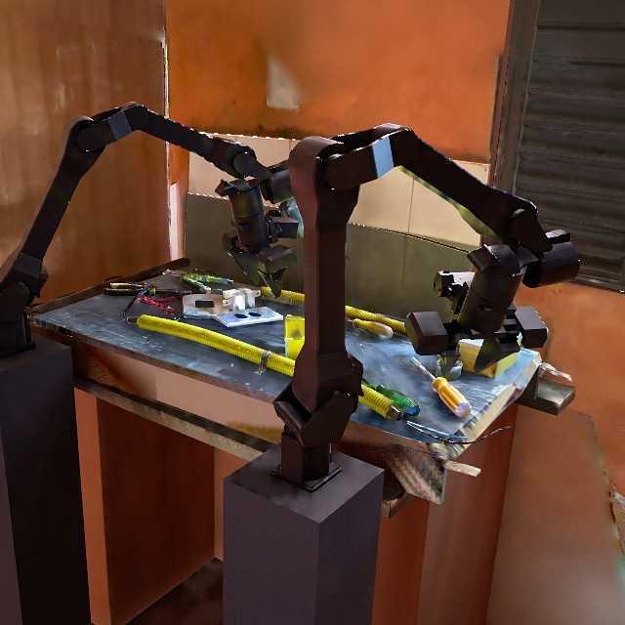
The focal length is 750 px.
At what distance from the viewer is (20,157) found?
1720 mm

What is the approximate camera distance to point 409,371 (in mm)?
1202

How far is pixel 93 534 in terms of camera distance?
5.912 feet

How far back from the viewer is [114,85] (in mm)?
1778

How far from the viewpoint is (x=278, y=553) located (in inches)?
34.09

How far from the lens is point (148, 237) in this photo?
6.362ft

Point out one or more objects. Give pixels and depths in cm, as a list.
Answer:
- electrical socket (241,302): 143.3 cm
- green snips (192,281): 155.1 cm
- orange nut driver (437,386): 111.5 cm
- yellow conduit (178,331): 126.9 cm
- yellow screwdriver (386,330): 130.6 cm

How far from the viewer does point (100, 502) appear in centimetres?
174.9

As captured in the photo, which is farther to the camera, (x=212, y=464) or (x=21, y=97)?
(x=212, y=464)

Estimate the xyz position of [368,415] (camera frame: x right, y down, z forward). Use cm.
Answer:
(7.9, 14.5, 105.3)

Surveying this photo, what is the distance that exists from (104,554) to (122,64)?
1167mm

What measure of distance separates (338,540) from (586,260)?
778 millimetres

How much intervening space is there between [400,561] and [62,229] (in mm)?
1125

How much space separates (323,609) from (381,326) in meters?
0.557

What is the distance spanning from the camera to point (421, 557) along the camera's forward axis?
4.048 ft

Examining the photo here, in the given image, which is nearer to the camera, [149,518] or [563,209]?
[563,209]

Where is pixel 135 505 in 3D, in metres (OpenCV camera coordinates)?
(-0.435, 0.473, 1.837)

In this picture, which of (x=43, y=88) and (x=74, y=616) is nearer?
(x=74, y=616)
